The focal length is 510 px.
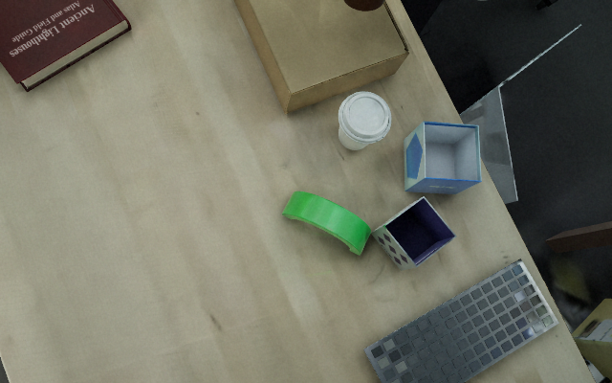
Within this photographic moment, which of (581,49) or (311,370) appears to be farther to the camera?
(581,49)

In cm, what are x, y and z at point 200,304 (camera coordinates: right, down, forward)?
(-16.0, 17.1, 76.9)

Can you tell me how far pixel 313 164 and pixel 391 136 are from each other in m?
0.15

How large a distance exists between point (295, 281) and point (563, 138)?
1.54 m

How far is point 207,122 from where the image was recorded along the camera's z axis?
2.731 feet

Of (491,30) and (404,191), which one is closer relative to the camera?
(404,191)

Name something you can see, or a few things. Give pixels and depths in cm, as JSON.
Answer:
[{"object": "open box", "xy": [422, 232], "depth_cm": 84.0}, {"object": "green arch block", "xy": [334, 219], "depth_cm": 75.3}, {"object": "grey angular panel", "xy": [492, 144], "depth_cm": 145.2}]

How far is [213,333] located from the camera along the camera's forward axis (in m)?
0.76

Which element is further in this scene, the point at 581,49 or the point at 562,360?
the point at 581,49

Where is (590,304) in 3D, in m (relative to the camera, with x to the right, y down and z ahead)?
(1.001, 0.395, 1.791)

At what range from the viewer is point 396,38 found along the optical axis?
820 millimetres

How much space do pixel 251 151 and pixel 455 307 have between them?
1.340ft

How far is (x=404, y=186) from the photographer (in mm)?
856

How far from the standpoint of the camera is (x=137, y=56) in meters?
0.84

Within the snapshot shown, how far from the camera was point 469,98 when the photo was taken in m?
1.90

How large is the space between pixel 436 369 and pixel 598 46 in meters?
1.80

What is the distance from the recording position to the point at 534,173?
1.87 metres

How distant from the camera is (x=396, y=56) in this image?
81.3 cm
